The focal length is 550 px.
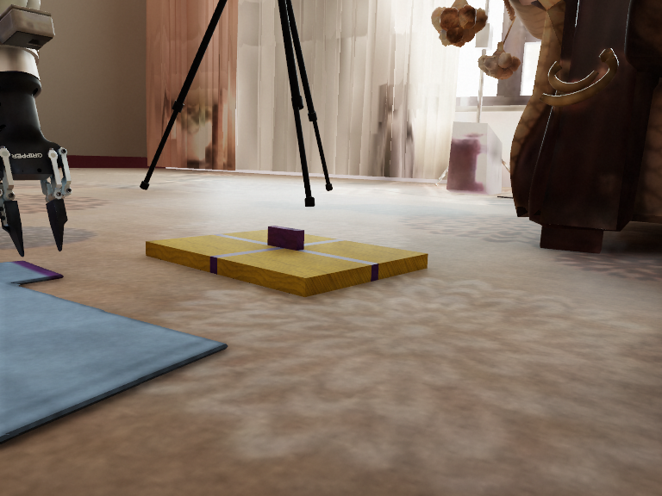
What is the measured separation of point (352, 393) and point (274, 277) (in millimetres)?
266

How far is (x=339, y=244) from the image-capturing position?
0.784m

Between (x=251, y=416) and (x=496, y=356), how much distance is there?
0.199m

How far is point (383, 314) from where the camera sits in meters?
0.507

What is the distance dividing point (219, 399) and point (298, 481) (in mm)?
94

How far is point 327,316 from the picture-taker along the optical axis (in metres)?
0.495

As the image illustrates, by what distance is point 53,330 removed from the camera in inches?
16.33

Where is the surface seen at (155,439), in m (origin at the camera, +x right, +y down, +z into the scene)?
(-0.087, 0.095, 0.272)

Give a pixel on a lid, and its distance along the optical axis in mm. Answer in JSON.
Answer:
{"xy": [342, 264], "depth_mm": 632}

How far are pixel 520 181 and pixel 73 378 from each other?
0.816 metres

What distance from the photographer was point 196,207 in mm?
1465

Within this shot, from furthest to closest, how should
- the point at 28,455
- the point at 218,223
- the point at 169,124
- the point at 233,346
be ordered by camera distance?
the point at 169,124
the point at 218,223
the point at 233,346
the point at 28,455

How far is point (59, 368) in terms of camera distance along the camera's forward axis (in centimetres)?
34.3

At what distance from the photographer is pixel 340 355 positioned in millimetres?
399

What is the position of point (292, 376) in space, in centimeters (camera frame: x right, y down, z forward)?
(-2.5, 8.3, 35.6)

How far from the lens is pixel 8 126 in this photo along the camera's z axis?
23.78 inches

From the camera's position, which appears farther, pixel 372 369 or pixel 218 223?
pixel 218 223

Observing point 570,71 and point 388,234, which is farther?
point 388,234
